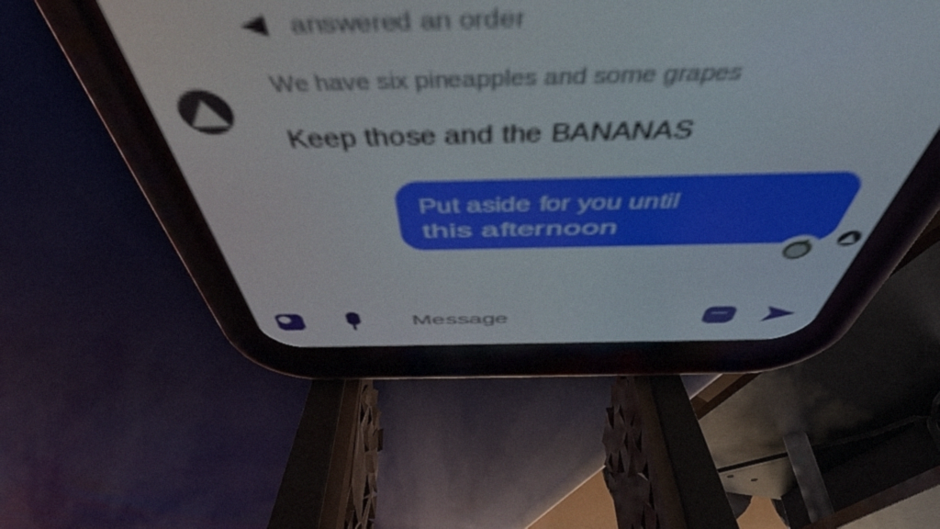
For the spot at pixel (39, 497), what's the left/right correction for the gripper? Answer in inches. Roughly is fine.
Left: 4 in
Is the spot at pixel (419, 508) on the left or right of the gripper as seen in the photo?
Left
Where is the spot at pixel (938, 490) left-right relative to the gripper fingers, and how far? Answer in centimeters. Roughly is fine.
Right: 29 cm
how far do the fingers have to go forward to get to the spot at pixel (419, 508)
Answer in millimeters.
17 mm
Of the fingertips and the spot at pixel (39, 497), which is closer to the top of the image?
The fingertips
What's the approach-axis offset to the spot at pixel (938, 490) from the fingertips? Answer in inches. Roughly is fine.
6 in
